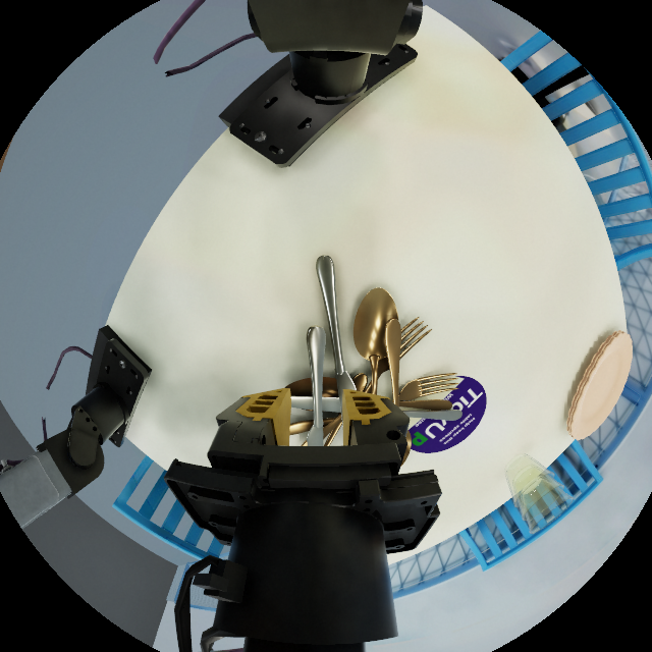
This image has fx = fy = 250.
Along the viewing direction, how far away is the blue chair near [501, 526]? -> about 0.521 meters
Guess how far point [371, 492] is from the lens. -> about 0.064 meters
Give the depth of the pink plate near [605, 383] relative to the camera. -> about 0.259 meters
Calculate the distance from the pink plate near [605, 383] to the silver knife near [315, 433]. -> about 0.553 meters
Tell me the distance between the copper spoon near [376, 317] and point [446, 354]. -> about 0.093 meters
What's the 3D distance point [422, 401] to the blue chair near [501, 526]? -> about 0.825 meters
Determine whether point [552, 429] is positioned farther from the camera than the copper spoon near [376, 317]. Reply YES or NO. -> YES
